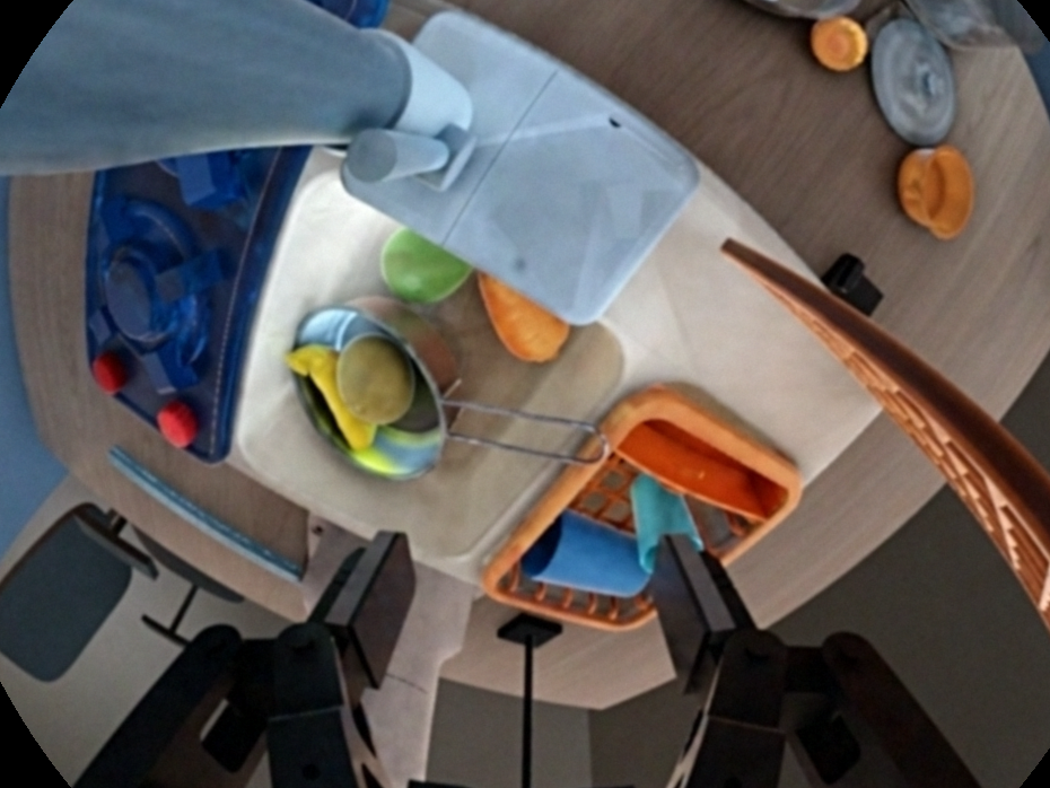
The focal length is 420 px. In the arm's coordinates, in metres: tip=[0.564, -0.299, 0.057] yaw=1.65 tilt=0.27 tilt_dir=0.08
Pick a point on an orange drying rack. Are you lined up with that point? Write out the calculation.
Orange drying rack: at (709, 466)
Where the gripper would land: (538, 342)
Gap right in the picture: about 0.089 m
Gap up in the picture: about -0.047 m
Picture right, in the arm's axes = (cos(yaw), sin(yaw)) = (cos(1.65), sin(1.65)) = (-0.079, 0.997)
Picture up, in the arm's axes = (-sin(yaw), cos(yaw)) = (-0.997, -0.079)
Move = gap right * picture right + gap up * picture up = 0.089 * (-0.079, 0.997) + (-0.047) * (-0.997, -0.079) = (0.040, 0.092) m
Goal = tip + move = (0.564, -0.299) + (0.040, 0.092) = (0.604, -0.207) m
Distance to move = sqrt(0.040^2 + 0.092^2) = 0.100 m
Lined up (within 0.02 m)? 0.100 >= 0.02, so no
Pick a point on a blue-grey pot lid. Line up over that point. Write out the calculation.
Blue-grey pot lid: at (912, 103)
Where the gripper would land: (538, 342)
Gap right in the picture: about 0.251 m
Gap up in the picture: about 0.175 m
Picture right, in the arm's axes = (cos(yaw), sin(yaw)) = (cos(1.65), sin(1.65)) = (-0.079, 0.997)
Picture up, in the arm's axes = (-sin(yaw), cos(yaw)) = (-0.997, -0.079)
Move = gap right * picture right + gap up * picture up = 0.251 * (-0.079, 0.997) + 0.175 * (-0.997, -0.079) = (-0.194, 0.236) m
Goal = tip + move = (0.564, -0.299) + (-0.194, 0.236) = (0.370, -0.063) m
Distance to move = sqrt((-0.194)^2 + 0.236^2) = 0.306 m
Lined up before moving (within 0.02 m)? 0.306 >= 0.02, so no
